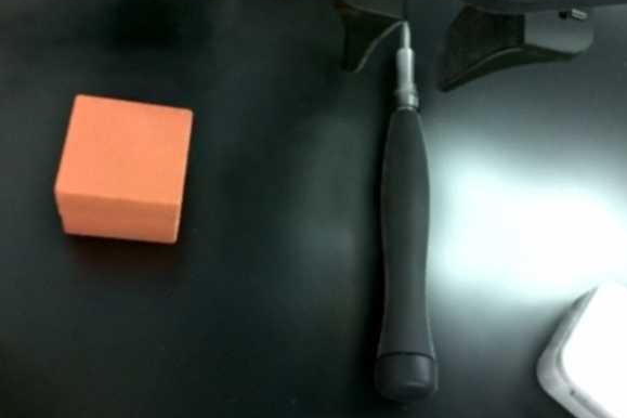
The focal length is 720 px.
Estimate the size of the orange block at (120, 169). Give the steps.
True size ~ 4.4 cm
Endpoints: (112, 236), (130, 101)
Size in pixels = sqrt((130 - 112)**2 + (236 - 101)**2) = 136 px
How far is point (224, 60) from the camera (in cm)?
27.8
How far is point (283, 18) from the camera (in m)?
0.296
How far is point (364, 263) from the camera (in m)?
0.250
